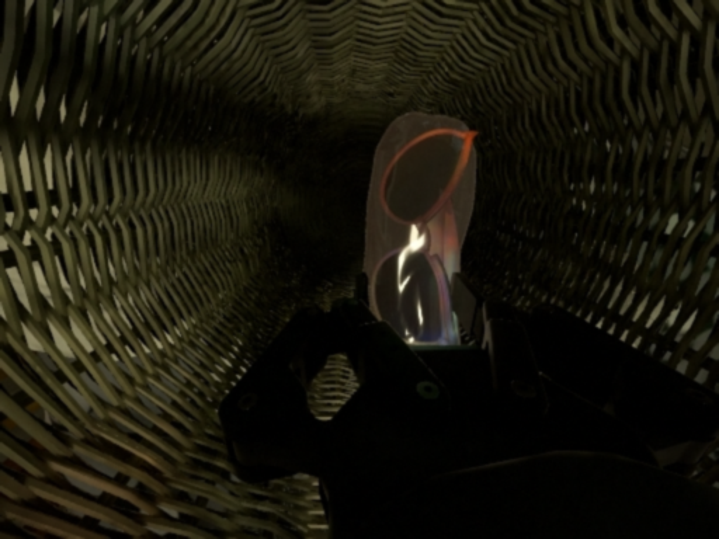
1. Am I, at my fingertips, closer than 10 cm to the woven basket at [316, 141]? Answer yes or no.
no
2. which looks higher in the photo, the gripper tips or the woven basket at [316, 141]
the woven basket at [316, 141]
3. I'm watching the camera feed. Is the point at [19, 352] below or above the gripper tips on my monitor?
below
